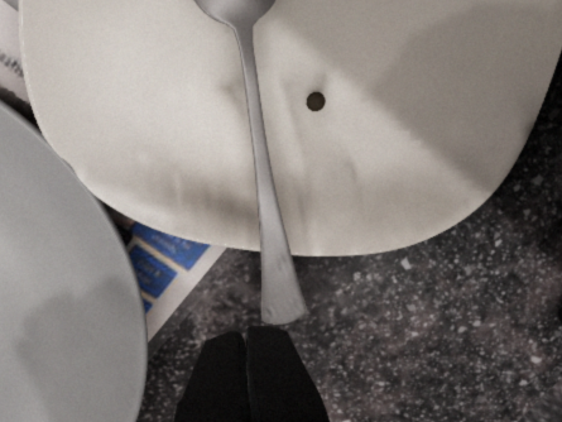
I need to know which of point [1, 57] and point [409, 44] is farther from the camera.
point [409, 44]

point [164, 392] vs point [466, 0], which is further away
point [164, 392]

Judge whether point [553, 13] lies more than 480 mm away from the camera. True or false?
false

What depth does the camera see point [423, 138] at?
approx. 216 mm

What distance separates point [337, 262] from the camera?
approx. 235 mm

